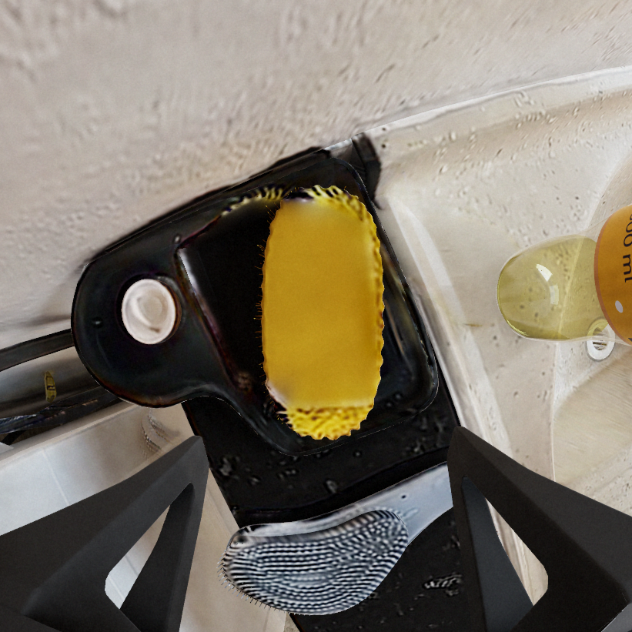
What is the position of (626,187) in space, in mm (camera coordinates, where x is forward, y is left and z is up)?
(332, -350, 140)

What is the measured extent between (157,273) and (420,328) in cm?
15.0

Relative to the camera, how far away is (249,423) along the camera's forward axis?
20.7 cm

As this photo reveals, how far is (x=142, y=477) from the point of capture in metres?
0.080

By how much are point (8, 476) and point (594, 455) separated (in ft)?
1.882

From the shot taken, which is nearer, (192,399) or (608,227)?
(608,227)

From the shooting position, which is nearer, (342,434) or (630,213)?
(630,213)

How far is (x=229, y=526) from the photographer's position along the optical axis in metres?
0.674

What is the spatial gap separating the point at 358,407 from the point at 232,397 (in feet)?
0.228

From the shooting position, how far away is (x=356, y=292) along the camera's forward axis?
180mm

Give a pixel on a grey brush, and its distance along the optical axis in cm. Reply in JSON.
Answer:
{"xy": [362, 530], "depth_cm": 19.6}

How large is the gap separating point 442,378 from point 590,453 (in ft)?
0.849

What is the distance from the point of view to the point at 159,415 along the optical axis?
0.626 meters

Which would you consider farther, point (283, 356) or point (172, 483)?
point (283, 356)

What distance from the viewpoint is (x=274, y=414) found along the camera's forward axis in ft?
0.740

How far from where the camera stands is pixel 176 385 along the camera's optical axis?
0.712 feet

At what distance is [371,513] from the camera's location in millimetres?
203

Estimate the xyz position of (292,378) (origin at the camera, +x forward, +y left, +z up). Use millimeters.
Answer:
(181, 11, -29)

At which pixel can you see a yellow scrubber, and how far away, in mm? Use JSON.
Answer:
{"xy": [304, 347], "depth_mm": 180}
